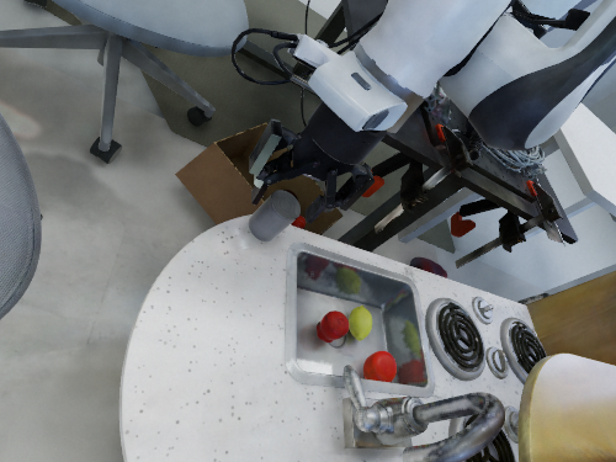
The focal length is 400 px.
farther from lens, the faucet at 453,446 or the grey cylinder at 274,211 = the grey cylinder
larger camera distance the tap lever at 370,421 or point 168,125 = point 168,125
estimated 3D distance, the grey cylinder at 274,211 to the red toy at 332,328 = 189 millimeters
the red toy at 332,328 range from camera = 556 millimeters
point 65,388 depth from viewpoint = 819 millimeters
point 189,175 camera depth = 1103 millimeters
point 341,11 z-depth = 1472 millimeters
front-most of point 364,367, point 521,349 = point 364,367
